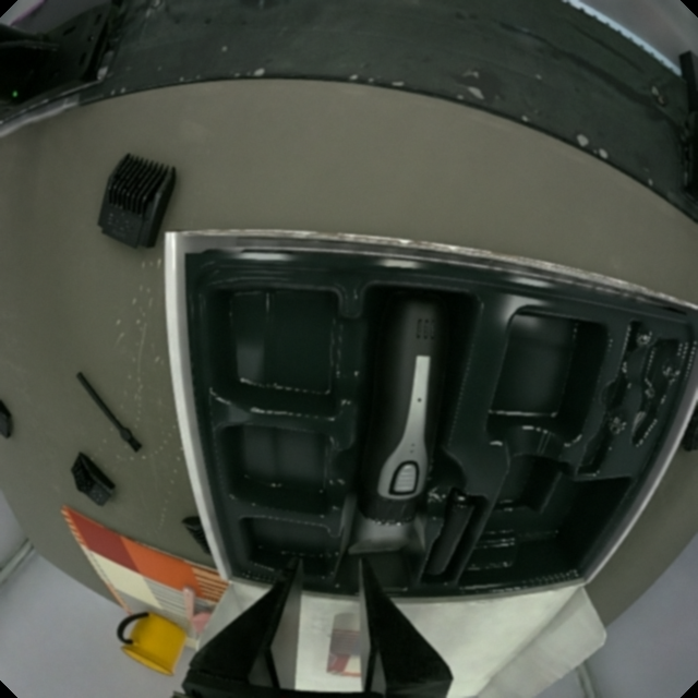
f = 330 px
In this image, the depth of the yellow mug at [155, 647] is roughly 0.28m.
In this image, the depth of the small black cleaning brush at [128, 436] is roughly 0.21m.
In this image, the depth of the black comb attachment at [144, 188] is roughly 0.15m.
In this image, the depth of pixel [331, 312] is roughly 0.14m.
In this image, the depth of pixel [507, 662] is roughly 0.20m.
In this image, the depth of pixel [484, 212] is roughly 0.15m.
